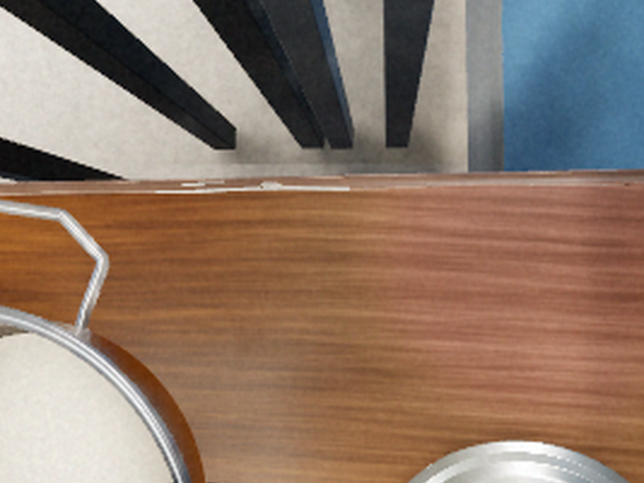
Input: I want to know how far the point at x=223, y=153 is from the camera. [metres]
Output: approximately 0.95 m
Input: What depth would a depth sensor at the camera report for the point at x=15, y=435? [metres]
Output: approximately 0.17 m
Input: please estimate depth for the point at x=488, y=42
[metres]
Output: approximately 0.69 m
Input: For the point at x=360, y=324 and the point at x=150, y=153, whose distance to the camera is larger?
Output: the point at x=150, y=153
